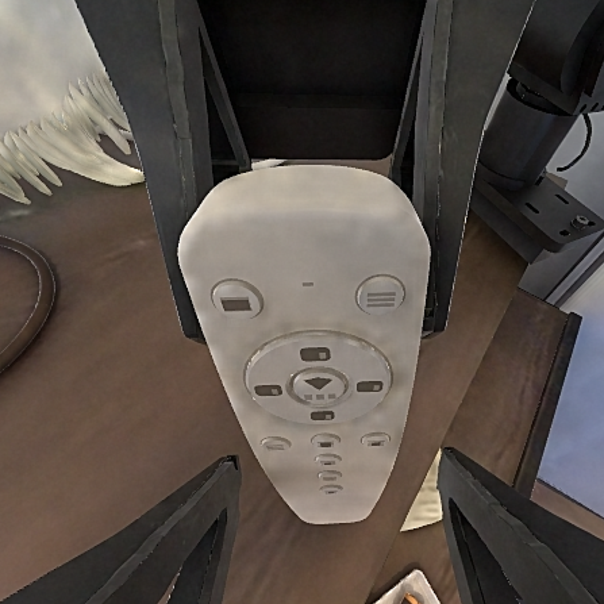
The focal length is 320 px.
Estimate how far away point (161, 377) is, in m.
0.203
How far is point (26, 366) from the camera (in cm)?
19.6
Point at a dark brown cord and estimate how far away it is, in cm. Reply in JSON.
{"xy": [11, 353], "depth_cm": 19.3}
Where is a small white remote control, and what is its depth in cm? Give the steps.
Location: (293, 376)
Edges: (218, 375), (425, 303)
Size in the image = sqrt((425 - 218)^2 + (375 - 303)^2) = 219 px
Actual size: about 4.0 cm
Depth = focal length * actual size / size in the image = 320 * 4.0 / 219 = 5.8 cm
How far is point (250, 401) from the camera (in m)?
0.068
